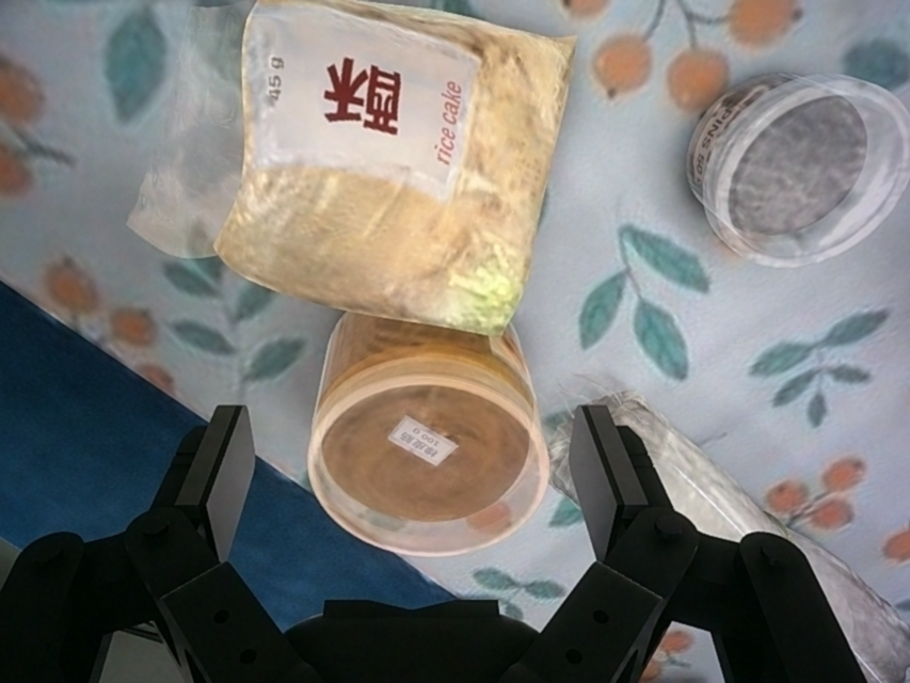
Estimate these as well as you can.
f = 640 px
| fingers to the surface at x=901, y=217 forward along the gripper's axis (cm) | 9 |
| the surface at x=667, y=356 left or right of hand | right |
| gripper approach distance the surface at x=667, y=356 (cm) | 9 |
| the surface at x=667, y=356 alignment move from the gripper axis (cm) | right: 11, then down: 4 |
